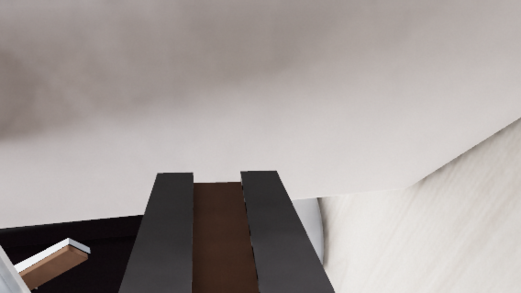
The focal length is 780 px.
In gripper coordinates, the offset from the fingertips to the point at (250,119) is 1 centimetre to the right, 0 centimetres up and 4 centimetres forward.
Depth-wise, along the approach, the point at (468,139) lies in front of the fingers by 7 centimetres.
The left/right gap between the gripper fingers and the point at (468,139) measures 5 centimetres to the right.
